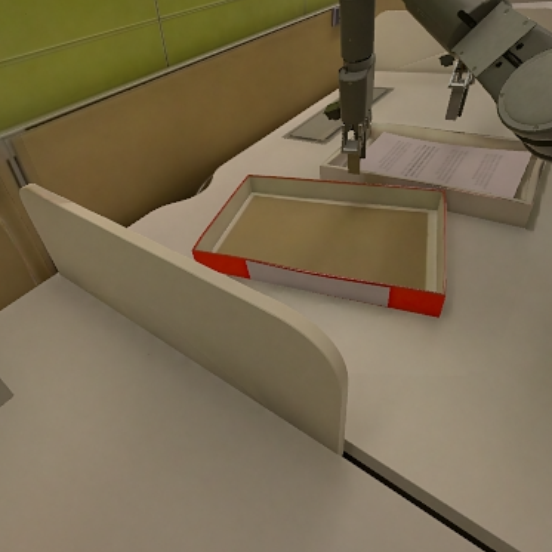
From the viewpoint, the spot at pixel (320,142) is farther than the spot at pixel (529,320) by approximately forty-six centimetres.
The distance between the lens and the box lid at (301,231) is seventy-four centimetres.
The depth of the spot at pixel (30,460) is forty-four centimetres.
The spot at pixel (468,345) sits fifty-five centimetres from the camera.
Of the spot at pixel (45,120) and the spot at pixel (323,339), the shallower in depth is the spot at pixel (323,339).
